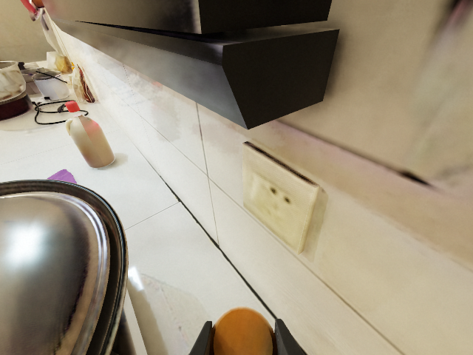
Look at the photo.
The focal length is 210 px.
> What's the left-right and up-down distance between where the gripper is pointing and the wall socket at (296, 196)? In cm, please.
Roughly 4.7cm to the right and 4.3cm up.
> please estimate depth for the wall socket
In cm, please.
17.5cm or so.
